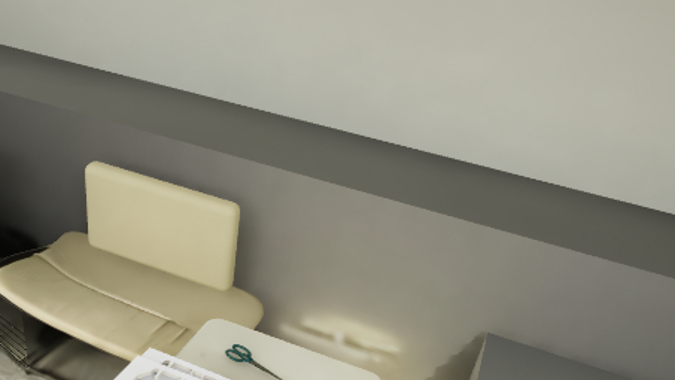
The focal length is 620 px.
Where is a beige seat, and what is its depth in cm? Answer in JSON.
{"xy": [172, 246], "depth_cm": 256.8}
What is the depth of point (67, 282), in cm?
253.8
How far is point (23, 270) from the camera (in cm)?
254.1
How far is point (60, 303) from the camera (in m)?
2.428
